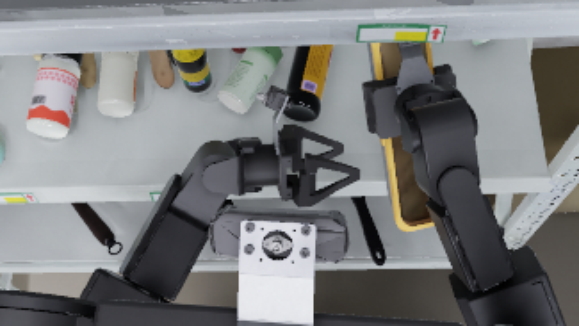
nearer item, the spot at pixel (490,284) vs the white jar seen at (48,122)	the spot at pixel (490,284)
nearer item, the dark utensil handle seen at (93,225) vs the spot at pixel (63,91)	the spot at pixel (63,91)
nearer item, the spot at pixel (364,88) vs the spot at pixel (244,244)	the spot at pixel (244,244)
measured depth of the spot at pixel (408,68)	815 millimetres
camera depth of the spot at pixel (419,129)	738 millimetres
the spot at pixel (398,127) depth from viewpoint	846 millimetres
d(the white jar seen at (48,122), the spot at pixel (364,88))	496 millimetres
